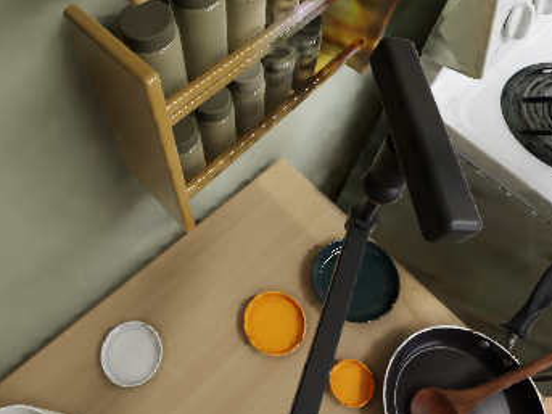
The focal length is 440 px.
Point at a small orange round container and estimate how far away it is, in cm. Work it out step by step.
Location: (353, 389)
Edge pixels: (336, 398), (366, 368)
Size in the image = sqrt((366 - 336)^2 + (398 - 368)^2) = 42 px
Actual size: about 5.9 cm
Depth = focal length * actual size / size in the image = 440 * 5.9 / 42 = 61.8 cm
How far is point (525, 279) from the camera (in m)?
0.826
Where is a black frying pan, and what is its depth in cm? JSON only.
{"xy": [451, 358], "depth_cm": 61.9}
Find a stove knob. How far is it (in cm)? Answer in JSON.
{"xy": [519, 28], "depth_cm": 61.2}
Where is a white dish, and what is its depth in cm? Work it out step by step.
Location: (140, 361)
Edge pixels: (101, 353), (162, 353)
Size in the image = 162 - 101 = 61 px
Actual size: about 8.6 cm
Depth = focal length * actual size / size in the image = 440 * 8.6 / 61 = 62.0 cm
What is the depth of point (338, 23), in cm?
53.6
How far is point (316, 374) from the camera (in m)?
0.394
